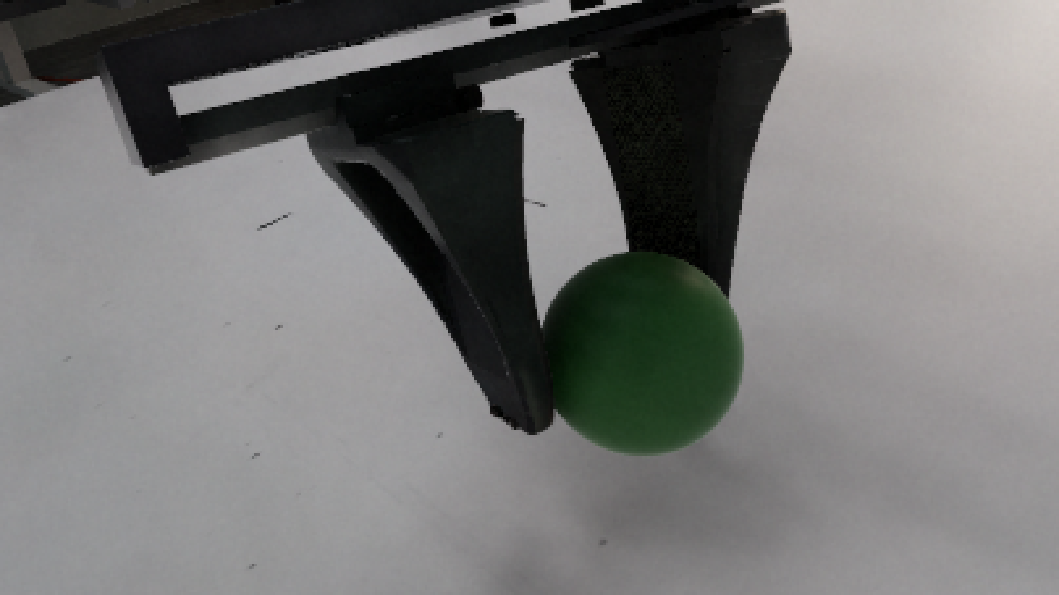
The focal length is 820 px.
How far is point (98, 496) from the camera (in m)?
0.21
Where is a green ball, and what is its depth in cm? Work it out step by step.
Pixel: (680, 360)
Edges: (643, 251), (643, 455)
Span in pixels = 455 - 251 = 204 px
True span ≈ 4.2 cm
Depth = focal length * true span / span in pixels = 820 * 4.2 / 204 = 16.9 cm
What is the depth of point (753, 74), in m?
0.17
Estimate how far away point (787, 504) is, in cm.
19.0
